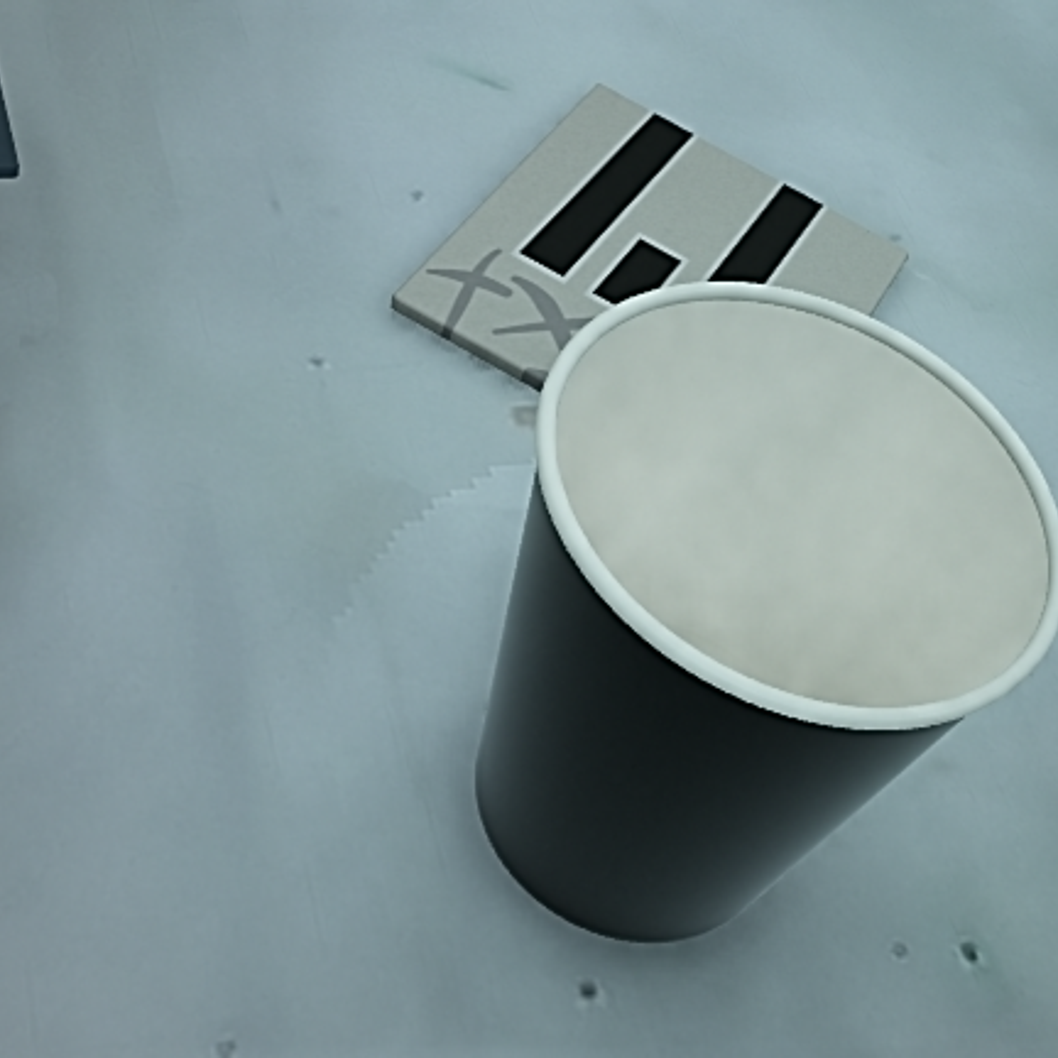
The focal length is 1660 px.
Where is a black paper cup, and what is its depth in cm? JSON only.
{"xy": [672, 735], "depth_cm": 24.5}
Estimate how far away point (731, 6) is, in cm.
52.4
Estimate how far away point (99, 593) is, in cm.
31.7
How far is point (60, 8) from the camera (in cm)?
41.9
